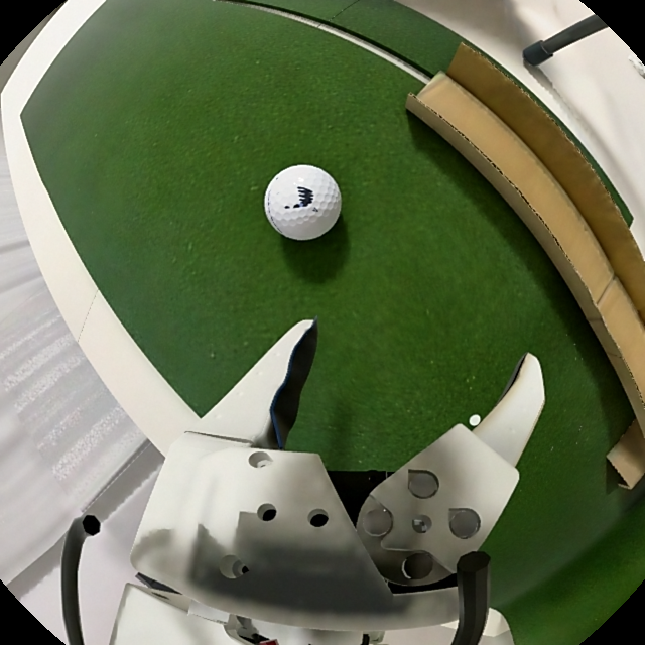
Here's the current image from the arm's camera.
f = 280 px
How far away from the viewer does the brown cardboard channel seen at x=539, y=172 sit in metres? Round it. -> 0.14
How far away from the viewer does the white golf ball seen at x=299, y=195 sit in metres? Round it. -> 0.13
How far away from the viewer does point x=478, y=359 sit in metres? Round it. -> 0.17
